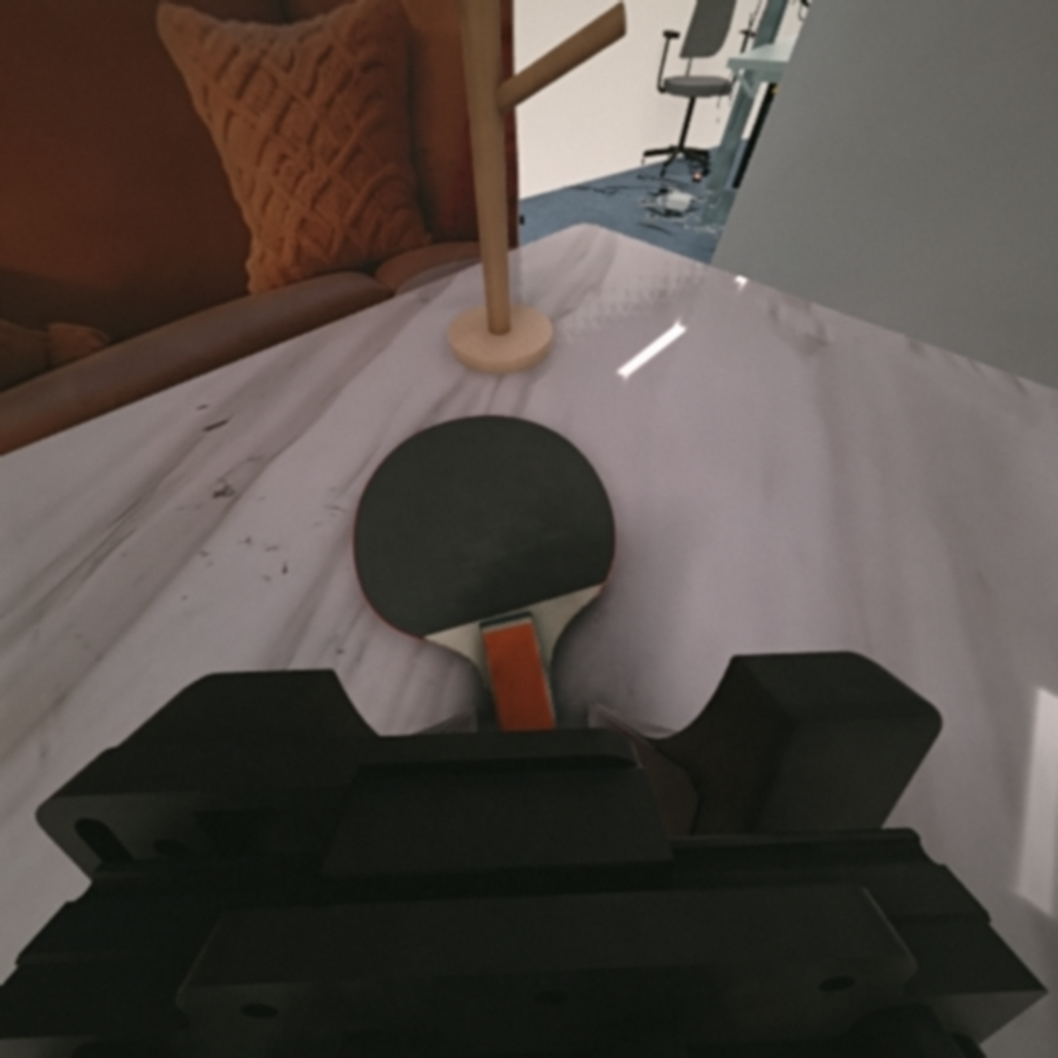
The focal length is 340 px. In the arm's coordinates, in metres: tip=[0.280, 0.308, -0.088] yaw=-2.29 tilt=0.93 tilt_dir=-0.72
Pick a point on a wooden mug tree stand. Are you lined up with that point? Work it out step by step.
Wooden mug tree stand: pixel (496, 346)
Spot straight below the gripper: (532, 714)
Error right in the picture ≈ -0.019 m
Error up in the picture ≈ 0.266 m
Picture right, in the arm's axes = (cos(yaw), sin(yaw)) = (cos(-2.29), sin(-2.29)) = (-0.659, -0.752)
Picture up, in the arm's axes = (-sin(yaw), cos(yaw)) = (0.752, -0.659)
Move = error right * picture right + error up * picture up = -0.019 * (-0.659, -0.752) + 0.266 * (0.752, -0.659) = (0.213, -0.161) m
Target = tip + move = (0.280, 0.308) + (0.213, -0.161) = (0.493, 0.147) m
Distance to move = sqrt(0.213^2 + (-0.161)^2) = 0.267 m
Lined up (within 0.02 m)? 0.267 >= 0.02, so no
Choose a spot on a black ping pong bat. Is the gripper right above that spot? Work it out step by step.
Black ping pong bat: pixel (503, 536)
Spot straight below the gripper: (532, 714)
Error right in the picture ≈ -0.012 m
Error up in the picture ≈ 0.087 m
Picture right, in the arm's axes = (cos(yaw), sin(yaw)) = (cos(-2.29), sin(-2.29)) = (-0.659, -0.752)
Picture up, in the arm's axes = (-sin(yaw), cos(yaw)) = (0.752, -0.659)
Move = error right * picture right + error up * picture up = -0.012 * (-0.659, -0.752) + 0.087 * (0.752, -0.659) = (0.073, -0.048) m
Target = tip + move = (0.280, 0.308) + (0.073, -0.048) = (0.353, 0.260) m
Distance to move = sqrt(0.073^2 + (-0.048)^2) = 0.087 m
Lined up (within 0.02 m)? 0.087 >= 0.02, so no
